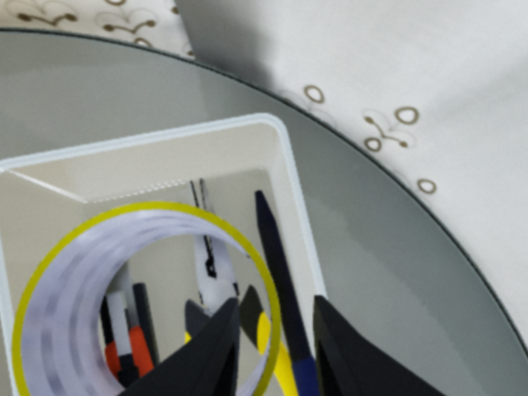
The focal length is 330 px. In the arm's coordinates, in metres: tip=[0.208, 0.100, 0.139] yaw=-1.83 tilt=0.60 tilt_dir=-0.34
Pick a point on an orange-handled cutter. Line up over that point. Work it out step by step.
Orange-handled cutter: at (119, 323)
Spot straight below the gripper: (272, 298)
Offset right in the picture: about -0.069 m
Offset up in the picture: about -0.009 m
Picture right, in the arm's axes = (cos(yaw), sin(yaw)) = (cos(-1.83), sin(-1.83)) = (-0.256, -0.967)
Picture up, in the arm's axes = (-sin(yaw), cos(yaw)) = (0.967, -0.256)
Move = offset right * picture right + offset up * picture up = -0.069 * (-0.256, -0.967) + (-0.009) * (0.967, -0.256) = (0.009, 0.069) m
Target = tip + move = (0.208, 0.100) + (0.009, 0.069) = (0.217, 0.169) m
Distance to move = sqrt(0.009^2 + 0.069^2) = 0.070 m
Lined up to begin with (within 0.02 m)? 0.070 >= 0.02, so no
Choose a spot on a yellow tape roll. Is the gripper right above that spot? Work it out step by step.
Yellow tape roll: at (67, 285)
Spot straight below the gripper: (272, 298)
Offset right in the picture: about -0.076 m
Offset up in the picture: about 0.010 m
Picture right, in the arm's axes = (cos(yaw), sin(yaw)) = (cos(-1.83), sin(-1.83)) = (-0.256, -0.967)
Picture up, in the arm's axes = (-sin(yaw), cos(yaw)) = (0.967, -0.256)
Move = offset right * picture right + offset up * picture up = -0.076 * (-0.256, -0.967) + 0.010 * (0.967, -0.256) = (0.029, 0.071) m
Target = tip + move = (0.208, 0.100) + (0.029, 0.071) = (0.237, 0.171) m
Distance to move = sqrt(0.029^2 + 0.071^2) = 0.077 m
Lined up (within 0.02 m)? 0.077 >= 0.02, so no
